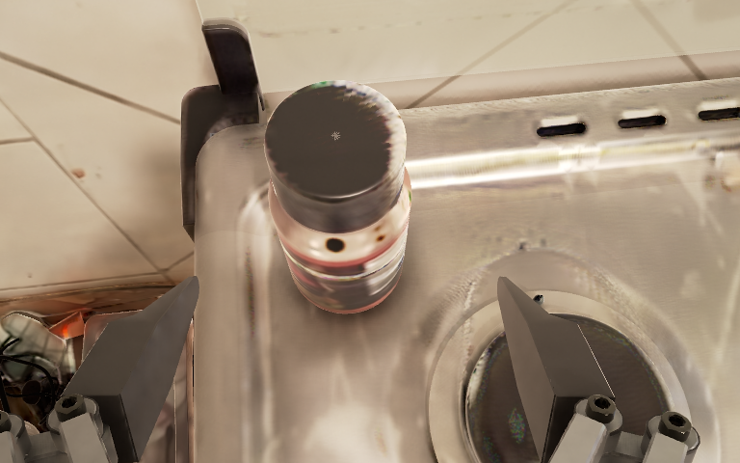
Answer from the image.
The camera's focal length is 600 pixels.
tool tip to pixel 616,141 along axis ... 4.6in.
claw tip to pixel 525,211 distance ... 5.0in.
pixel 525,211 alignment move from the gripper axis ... Right 3.2in, down 1.1in.
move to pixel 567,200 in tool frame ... Right 4.0in, down 1.0in, forward 3.9in.
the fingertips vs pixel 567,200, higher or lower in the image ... Lower.
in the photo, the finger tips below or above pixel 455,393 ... Above.
